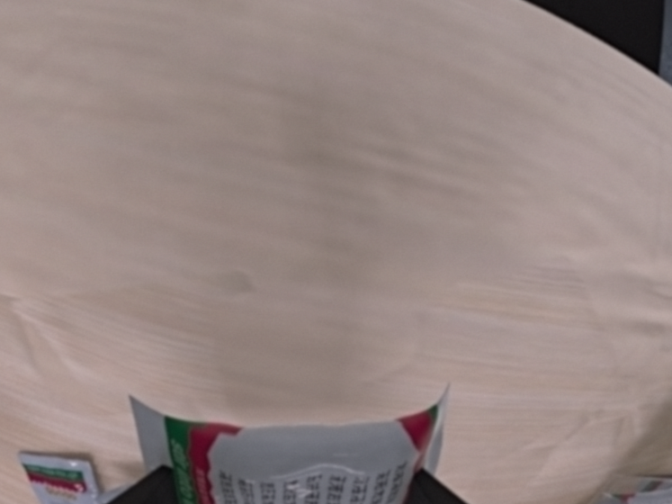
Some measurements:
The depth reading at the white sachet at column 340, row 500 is 73 mm.
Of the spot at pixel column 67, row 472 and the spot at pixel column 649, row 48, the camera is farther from the spot at pixel column 649, row 48.
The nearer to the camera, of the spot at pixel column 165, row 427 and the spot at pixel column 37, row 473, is the spot at pixel column 165, row 427.
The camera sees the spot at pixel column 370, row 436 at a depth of 75 mm.
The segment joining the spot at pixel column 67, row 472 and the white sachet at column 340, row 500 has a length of 143 mm.
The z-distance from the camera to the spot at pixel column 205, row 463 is 73 mm.
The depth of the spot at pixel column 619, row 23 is 571 mm.
